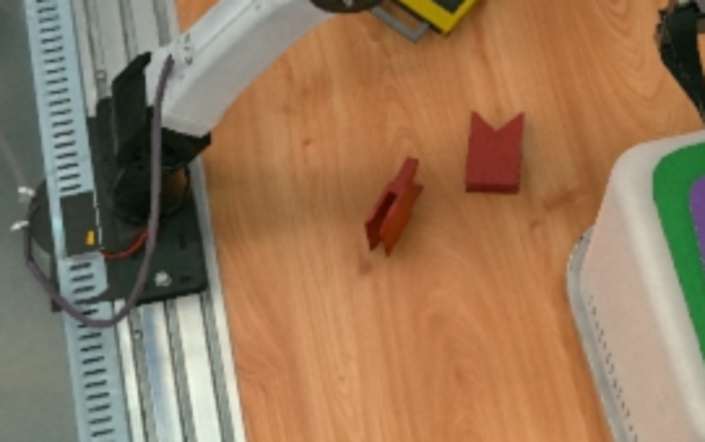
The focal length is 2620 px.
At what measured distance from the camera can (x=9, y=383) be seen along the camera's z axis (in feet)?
6.933

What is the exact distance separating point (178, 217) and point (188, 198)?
0.059 ft

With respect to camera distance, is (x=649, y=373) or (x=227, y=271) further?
(x=227, y=271)

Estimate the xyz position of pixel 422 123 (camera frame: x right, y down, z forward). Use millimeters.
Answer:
(59, -82, 2198)

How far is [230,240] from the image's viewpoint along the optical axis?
7.096ft

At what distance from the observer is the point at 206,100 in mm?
2024

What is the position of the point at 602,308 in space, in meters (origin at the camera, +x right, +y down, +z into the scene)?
(0.194, 0.068, 2.036)

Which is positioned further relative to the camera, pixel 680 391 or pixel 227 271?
pixel 227 271

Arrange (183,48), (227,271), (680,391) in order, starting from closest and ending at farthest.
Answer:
(680,391) → (183,48) → (227,271)

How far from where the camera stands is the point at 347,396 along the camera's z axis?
207.8 centimetres

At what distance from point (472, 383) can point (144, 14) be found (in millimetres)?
466

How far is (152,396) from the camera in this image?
6.873 feet

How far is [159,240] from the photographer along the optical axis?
7.066ft

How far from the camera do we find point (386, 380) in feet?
6.826

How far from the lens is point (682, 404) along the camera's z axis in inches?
73.39

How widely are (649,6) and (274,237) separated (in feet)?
1.249

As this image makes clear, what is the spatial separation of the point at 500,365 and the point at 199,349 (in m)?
0.243

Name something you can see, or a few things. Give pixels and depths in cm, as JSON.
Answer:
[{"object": "red block", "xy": [487, 175], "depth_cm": 214.5}]
